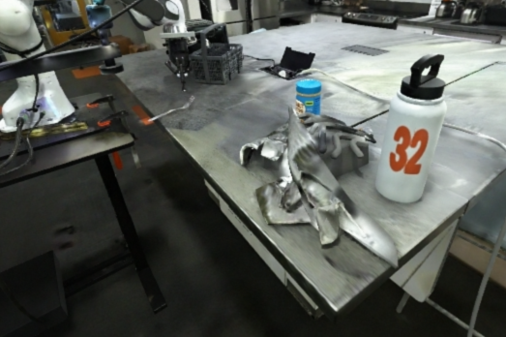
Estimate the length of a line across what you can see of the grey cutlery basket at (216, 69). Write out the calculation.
Real size ≈ 25.1 cm
Edge pixels: (216, 24), (216, 84)
Apparent size = 84 − 24 = 60 px
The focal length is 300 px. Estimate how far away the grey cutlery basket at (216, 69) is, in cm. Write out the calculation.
Depth = focal length × real size / apparent size = 300 × 25.1 / 60 = 125.5 cm
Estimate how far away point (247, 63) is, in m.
1.502
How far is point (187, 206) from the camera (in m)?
2.007
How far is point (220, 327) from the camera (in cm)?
131.9
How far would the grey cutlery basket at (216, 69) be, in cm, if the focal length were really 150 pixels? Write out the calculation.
Depth = focal length × real size / apparent size = 150 × 25.1 / 60 = 62.8 cm
